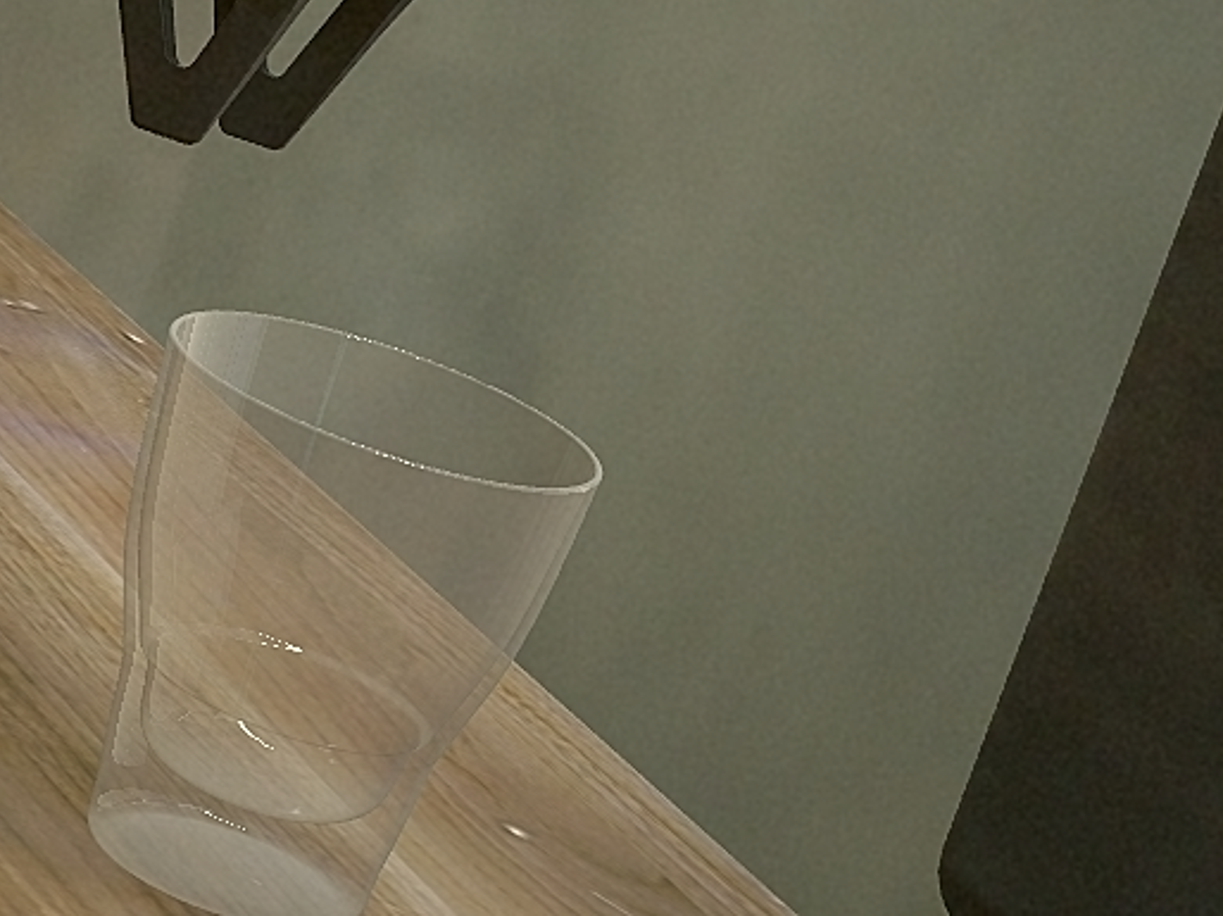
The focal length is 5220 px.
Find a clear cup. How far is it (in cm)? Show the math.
Location: (339, 529)
Opposite edges: (124, 584), (499, 677)
Apparent span = sqrt((499 - 124)^2 + (677 - 584)^2) = 386 px
True span: about 7.8 cm
Distance = focal length * true span / apparent span = 5220 * 7.8 / 386 = 105.5 cm
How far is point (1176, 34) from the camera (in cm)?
231.6
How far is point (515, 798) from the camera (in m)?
1.20
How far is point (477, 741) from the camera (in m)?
1.23
